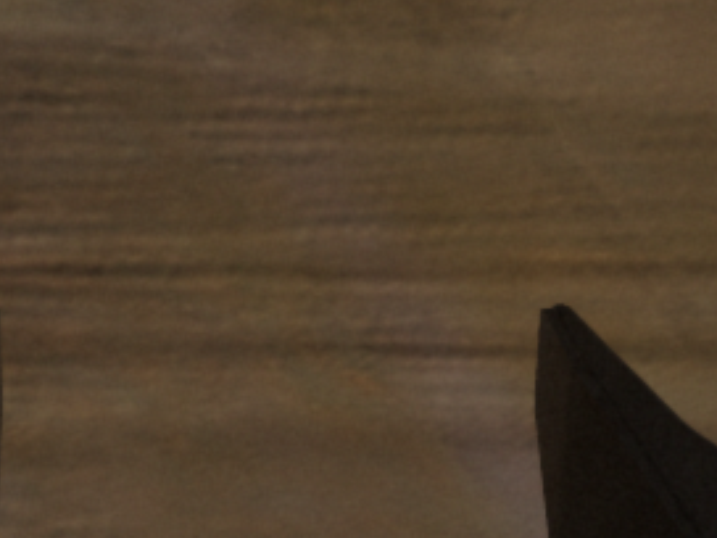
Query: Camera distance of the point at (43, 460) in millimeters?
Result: 388
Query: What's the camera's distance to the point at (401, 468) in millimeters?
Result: 398
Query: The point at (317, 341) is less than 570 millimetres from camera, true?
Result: yes
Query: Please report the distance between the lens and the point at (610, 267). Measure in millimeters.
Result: 374
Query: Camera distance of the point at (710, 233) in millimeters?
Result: 371
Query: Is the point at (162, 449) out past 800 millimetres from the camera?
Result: no
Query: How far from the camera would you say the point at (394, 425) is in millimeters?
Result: 392
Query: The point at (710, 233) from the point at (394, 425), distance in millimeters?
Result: 80
